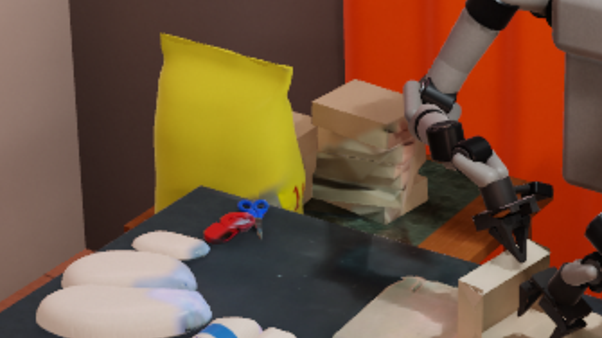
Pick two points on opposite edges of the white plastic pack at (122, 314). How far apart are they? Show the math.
Real size ≈ 29.9 cm
Opposite edges: (37, 310), (210, 319)
Size in the image = √((210 − 37)² + (319 − 310)²) = 173 px
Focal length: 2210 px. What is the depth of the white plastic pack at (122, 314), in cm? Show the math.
Distance from the camera = focal length × real size ÷ size in the image = 2210 × 29.9 ÷ 173 = 382.0 cm
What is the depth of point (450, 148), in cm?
377.6
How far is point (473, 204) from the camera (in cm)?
460.6
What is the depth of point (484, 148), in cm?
375.4
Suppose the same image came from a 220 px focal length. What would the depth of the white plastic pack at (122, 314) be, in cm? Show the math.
Distance from the camera = focal length × real size ÷ size in the image = 220 × 29.9 ÷ 173 = 38.0 cm
